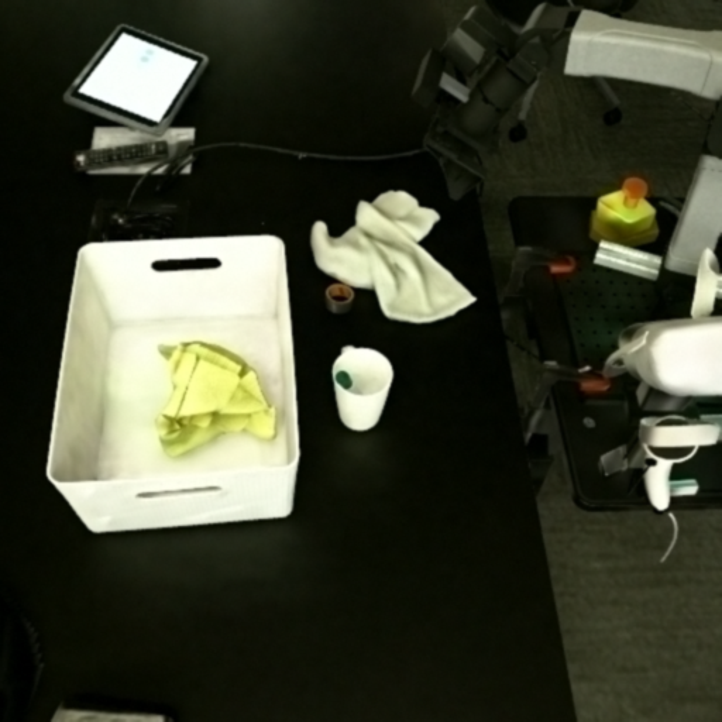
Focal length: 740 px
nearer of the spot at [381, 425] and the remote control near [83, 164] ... the spot at [381, 425]
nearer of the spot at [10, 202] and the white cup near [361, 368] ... the white cup near [361, 368]
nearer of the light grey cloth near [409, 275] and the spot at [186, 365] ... the spot at [186, 365]
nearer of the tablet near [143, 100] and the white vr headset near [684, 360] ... the white vr headset
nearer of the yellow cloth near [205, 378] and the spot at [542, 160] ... the yellow cloth near [205, 378]
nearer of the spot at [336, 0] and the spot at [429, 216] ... the spot at [429, 216]
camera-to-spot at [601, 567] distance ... 5.7 ft
